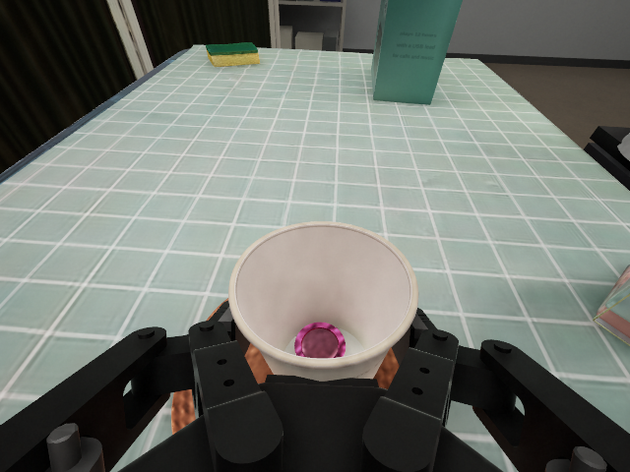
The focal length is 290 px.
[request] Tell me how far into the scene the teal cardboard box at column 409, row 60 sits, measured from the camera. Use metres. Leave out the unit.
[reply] 0.452
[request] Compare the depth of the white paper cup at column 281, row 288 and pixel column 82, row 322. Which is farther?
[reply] pixel column 82, row 322
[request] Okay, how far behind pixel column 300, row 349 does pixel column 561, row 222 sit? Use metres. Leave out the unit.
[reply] 0.125
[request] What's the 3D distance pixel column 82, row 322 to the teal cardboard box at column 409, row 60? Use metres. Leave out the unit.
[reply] 0.517
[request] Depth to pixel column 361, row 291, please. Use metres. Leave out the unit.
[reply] 0.155
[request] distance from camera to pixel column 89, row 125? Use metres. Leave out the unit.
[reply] 0.412
